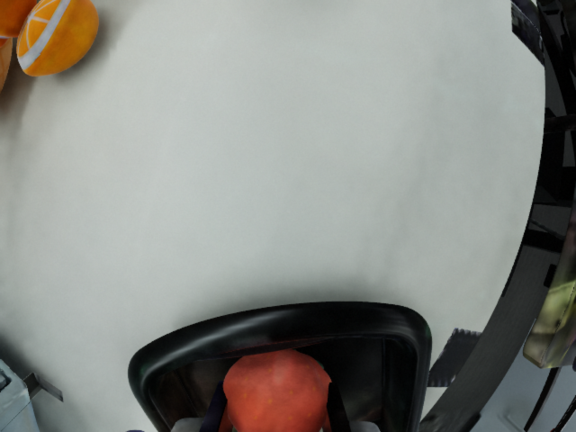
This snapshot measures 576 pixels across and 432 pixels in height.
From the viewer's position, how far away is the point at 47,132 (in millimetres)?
103

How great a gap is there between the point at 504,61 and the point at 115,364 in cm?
34.1

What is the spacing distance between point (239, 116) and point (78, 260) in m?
0.120

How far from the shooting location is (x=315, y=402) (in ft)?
0.270

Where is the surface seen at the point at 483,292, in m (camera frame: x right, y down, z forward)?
(0.132, 0.051, 0.135)

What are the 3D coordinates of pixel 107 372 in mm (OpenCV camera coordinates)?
(-120, 104, 121)

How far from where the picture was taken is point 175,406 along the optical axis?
0.107 m

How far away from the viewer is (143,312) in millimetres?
119

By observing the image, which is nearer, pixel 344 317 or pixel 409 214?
pixel 344 317

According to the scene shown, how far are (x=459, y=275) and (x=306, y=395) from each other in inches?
4.47

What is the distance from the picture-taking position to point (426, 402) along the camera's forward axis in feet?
0.468

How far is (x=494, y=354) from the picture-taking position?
108.0 cm

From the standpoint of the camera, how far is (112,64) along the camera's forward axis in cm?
10.3

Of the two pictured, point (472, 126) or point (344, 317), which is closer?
point (344, 317)

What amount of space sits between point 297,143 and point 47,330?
0.210 metres

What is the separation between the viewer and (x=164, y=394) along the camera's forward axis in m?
0.101

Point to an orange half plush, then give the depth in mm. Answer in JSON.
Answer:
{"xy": [67, 24], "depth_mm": 68}
